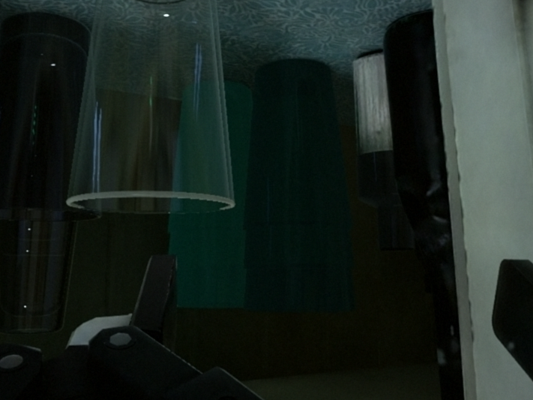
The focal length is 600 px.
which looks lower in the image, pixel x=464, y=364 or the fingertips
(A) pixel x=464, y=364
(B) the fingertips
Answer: (A)
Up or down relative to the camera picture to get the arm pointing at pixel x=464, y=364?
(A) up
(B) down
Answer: (B)
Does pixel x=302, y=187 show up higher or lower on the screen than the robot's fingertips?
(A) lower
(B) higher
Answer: (B)
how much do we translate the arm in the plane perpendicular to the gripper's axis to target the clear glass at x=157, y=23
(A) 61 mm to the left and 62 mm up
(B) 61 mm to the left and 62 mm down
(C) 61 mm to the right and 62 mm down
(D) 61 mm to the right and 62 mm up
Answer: (A)
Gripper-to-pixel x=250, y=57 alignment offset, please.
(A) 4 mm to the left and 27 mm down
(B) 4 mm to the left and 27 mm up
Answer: (B)
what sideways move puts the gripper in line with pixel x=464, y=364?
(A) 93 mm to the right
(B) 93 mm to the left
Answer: (A)
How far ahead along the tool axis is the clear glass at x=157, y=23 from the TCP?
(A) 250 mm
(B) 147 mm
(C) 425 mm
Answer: (B)
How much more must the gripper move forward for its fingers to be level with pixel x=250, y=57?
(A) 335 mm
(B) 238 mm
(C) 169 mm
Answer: (A)
